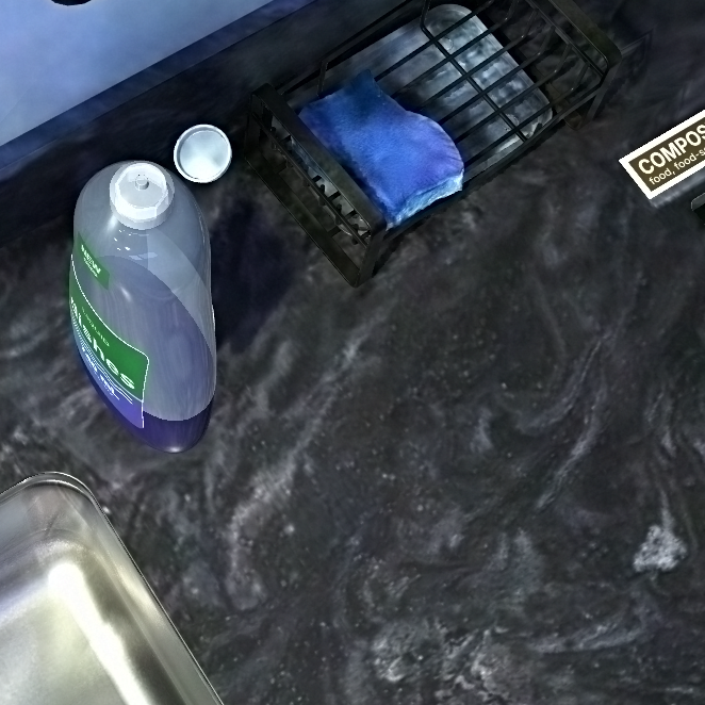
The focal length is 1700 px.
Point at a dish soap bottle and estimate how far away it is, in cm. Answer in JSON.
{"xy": [118, 318], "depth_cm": 82.8}
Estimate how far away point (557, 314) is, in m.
1.022
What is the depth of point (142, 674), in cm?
107.2
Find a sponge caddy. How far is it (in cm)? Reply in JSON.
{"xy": [260, 164], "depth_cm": 105.7}
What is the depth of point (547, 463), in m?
0.985
